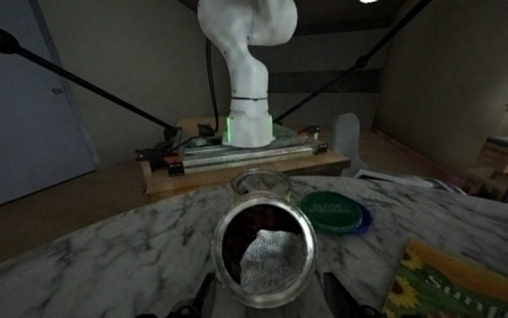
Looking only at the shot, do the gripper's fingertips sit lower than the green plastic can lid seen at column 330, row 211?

Yes.

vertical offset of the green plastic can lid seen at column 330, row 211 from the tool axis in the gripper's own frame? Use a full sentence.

The green plastic can lid seen at column 330, row 211 is 32 mm up.

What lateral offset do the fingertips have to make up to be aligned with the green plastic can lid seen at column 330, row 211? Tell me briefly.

Best guess: 104 mm right.

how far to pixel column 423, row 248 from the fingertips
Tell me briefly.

About 191 mm.

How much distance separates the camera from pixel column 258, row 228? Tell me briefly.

About 166 mm.

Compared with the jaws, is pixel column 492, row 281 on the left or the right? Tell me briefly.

Pixel column 492, row 281? right.

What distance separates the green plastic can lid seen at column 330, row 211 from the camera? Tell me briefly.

It's 253 mm away.

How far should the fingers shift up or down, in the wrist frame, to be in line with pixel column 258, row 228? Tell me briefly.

Just 33 mm up.

